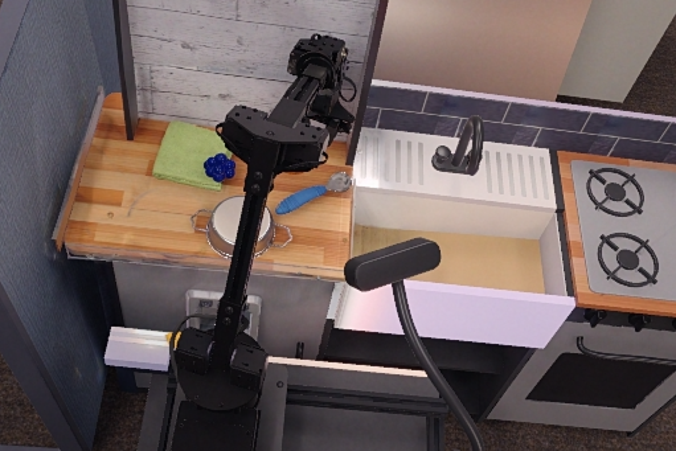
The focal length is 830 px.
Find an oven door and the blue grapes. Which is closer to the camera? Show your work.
Oven door: at (585, 380), depth ~ 143.5 cm
Blue grapes: at (212, 165), depth ~ 118.9 cm
Compare the depths: 118.9 < 143.5
Closer: blue grapes
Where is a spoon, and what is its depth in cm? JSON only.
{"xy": [291, 203], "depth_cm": 119.2}
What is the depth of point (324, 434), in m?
1.06
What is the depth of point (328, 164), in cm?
126.4
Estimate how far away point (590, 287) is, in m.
1.19
